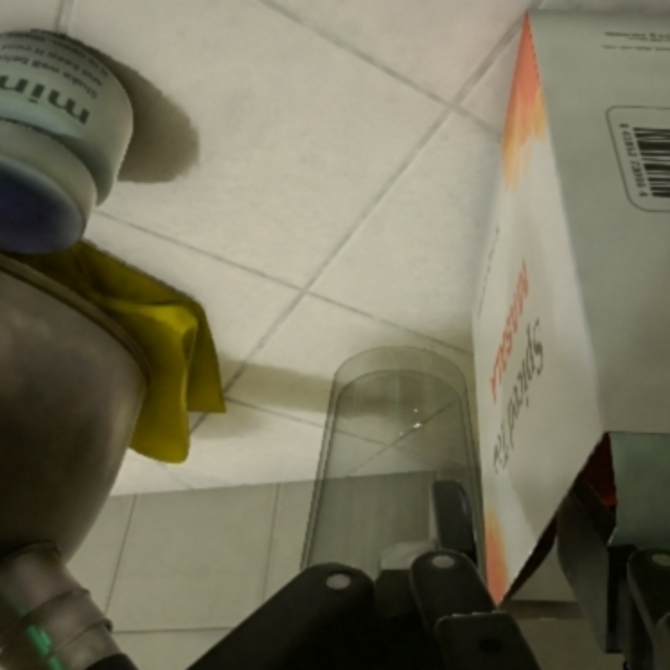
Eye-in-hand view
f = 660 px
How far should you strafe to line up with the spot at (45, 649)?
Answer: Left by 14.1 centimetres
Still short of the spot at (45, 649) after the jaws advance 7.5 centimetres straight ahead? Return a boolean.
Answer: False
What's the left-right separation from the fingertips to the spot at (554, 570)?
Answer: Right by 1.9 centimetres
How much further along its pointing direction must the tool tip go to reach the level of the spot at (554, 570)?
Answer: 2.6 centimetres
